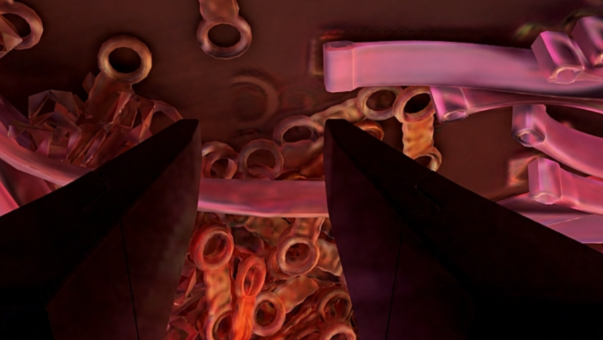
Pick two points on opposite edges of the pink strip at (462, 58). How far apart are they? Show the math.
Real size: about 1.7 cm
Edges: (462, 87), (463, 42)
Size in the image = sqrt((463 - 462)^2 + (87 - 42)^2) = 45 px
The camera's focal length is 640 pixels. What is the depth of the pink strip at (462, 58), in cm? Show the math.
Depth = focal length * real size / size in the image = 640 * 1.7 / 45 = 24.2 cm
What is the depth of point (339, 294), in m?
0.32
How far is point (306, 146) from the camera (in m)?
0.28
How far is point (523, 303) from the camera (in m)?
0.06
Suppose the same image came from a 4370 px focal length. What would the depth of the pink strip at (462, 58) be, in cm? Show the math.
Depth = focal length * real size / size in the image = 4370 * 1.7 / 45 = 165.1 cm
